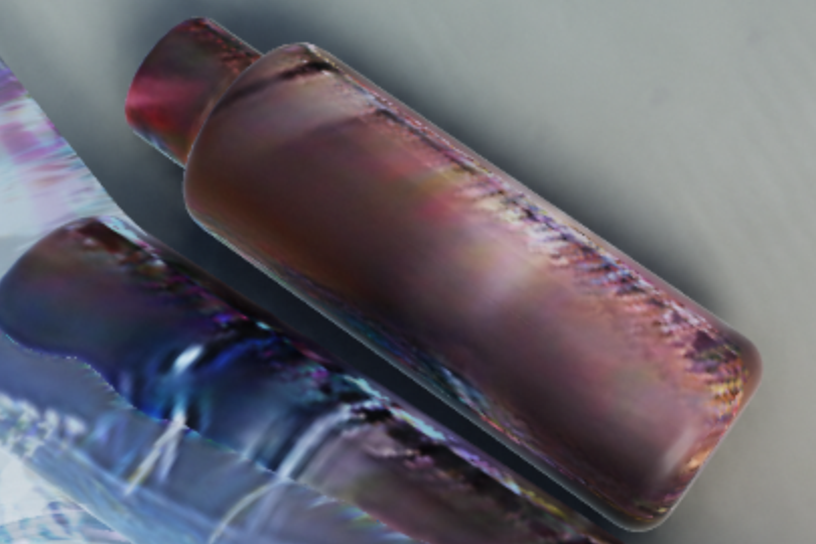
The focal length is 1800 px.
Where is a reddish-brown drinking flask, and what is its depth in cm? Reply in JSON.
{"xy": [440, 291], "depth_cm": 44.8}
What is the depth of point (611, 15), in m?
0.51
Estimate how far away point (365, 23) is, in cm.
52.0
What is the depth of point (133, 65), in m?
0.53
